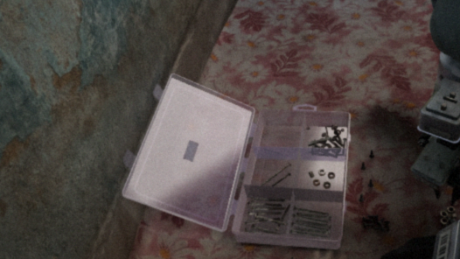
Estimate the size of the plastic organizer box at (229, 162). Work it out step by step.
True size ≈ 31.7 cm
Endpoints: (141, 143), (345, 188)
Apparent size = sqrt((345 - 141)^2 + (188 - 143)^2) = 209 px
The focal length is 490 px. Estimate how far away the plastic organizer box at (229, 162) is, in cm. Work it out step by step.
Distance from the camera = focal length * true size / apparent size = 490 * 31.7 / 209 = 74.3 cm
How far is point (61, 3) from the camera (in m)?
0.541
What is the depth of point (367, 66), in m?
0.946
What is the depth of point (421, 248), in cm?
40.0
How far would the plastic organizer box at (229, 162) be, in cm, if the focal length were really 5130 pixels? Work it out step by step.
Distance from the camera = focal length * true size / apparent size = 5130 * 31.7 / 209 = 778.1 cm
